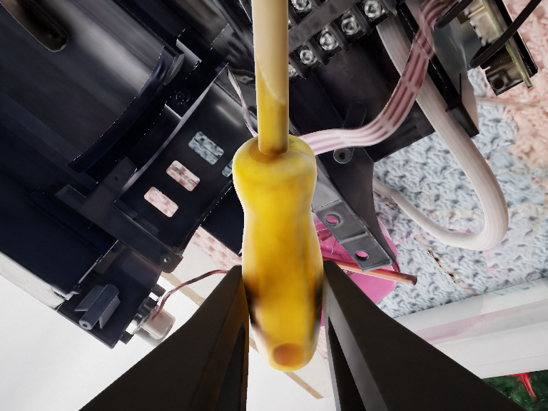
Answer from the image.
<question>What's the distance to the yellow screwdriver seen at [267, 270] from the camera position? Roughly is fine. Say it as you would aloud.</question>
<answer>nine centimetres</answer>
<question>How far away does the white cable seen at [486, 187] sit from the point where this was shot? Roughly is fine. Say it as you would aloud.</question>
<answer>fourteen centimetres</answer>
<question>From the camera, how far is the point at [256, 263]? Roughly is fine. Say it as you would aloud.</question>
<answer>nine centimetres</answer>
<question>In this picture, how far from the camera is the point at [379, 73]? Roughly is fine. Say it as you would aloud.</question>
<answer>sixteen centimetres</answer>
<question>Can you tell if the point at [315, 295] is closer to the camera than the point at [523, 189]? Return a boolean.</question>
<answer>true</answer>
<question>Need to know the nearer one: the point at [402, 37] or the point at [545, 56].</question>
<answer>the point at [402, 37]</answer>
